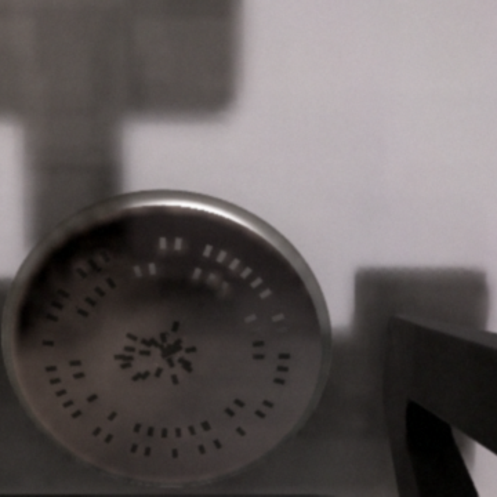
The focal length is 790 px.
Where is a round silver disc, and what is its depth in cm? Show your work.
Location: (151, 309)
Opposite edges: (55, 226), (278, 450)
Span in the image = sqrt((278 - 55)^2 + (450 - 226)^2) = 316 px
True span ≈ 5.1 cm
Distance from the camera = focal length * true span / span in the image = 790 * 5.1 / 316 = 12.7 cm
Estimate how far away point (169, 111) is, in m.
0.11
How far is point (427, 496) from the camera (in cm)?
9.5
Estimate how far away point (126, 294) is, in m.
0.12
